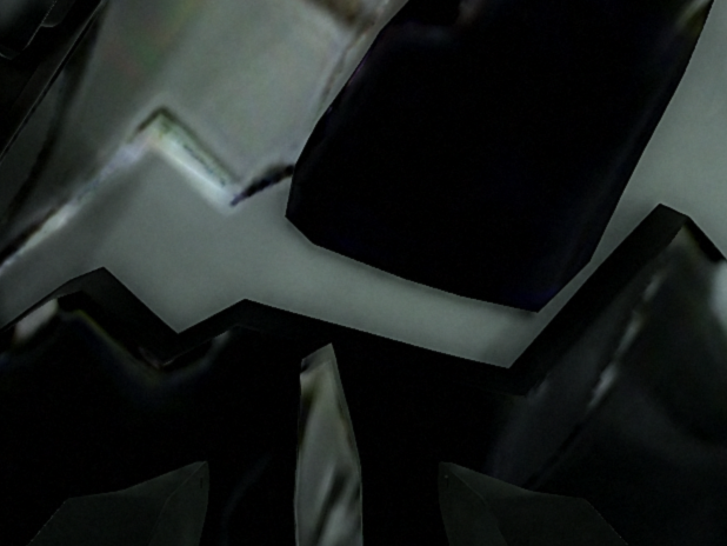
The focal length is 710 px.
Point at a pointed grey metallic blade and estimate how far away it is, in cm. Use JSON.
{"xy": [337, 527], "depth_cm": 12.1}
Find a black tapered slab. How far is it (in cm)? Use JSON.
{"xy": [509, 205], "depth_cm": 12.0}
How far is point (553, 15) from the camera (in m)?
0.113
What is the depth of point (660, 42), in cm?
11.6
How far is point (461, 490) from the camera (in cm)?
9.6
